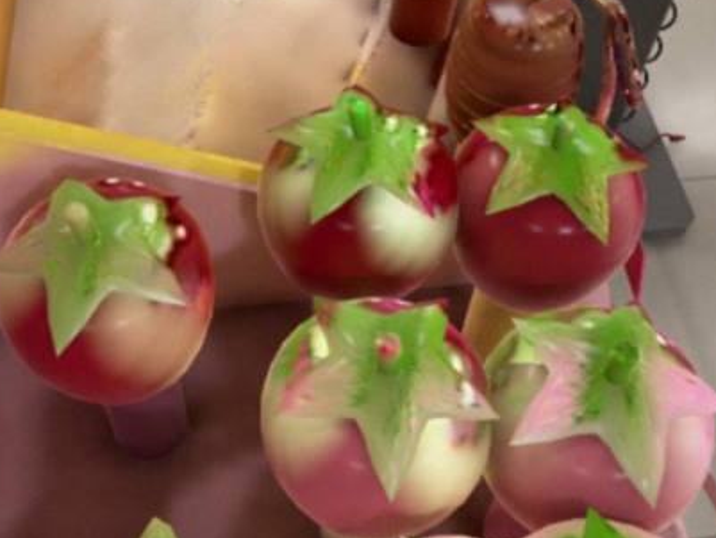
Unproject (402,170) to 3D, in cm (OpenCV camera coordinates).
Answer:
(0.7, -1.6, 15.1)

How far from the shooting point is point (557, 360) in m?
0.135

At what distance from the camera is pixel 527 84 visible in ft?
0.601

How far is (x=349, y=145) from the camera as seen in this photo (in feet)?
0.496

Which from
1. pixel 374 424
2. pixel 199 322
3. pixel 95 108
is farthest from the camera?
pixel 95 108

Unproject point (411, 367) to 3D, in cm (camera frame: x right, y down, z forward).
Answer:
(0.7, 1.3, 13.2)

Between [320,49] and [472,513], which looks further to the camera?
[320,49]

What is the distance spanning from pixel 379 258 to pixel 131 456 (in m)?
0.078

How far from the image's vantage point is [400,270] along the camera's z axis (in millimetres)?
157

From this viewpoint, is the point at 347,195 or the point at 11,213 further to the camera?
the point at 11,213

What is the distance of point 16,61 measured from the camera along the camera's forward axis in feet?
0.804

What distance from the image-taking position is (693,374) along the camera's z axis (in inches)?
5.52

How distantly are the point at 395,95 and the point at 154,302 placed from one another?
12.4 cm

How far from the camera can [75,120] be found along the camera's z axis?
9.28 inches

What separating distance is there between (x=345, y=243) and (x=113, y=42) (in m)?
0.131

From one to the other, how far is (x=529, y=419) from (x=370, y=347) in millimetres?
24

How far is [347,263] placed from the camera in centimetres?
15.4

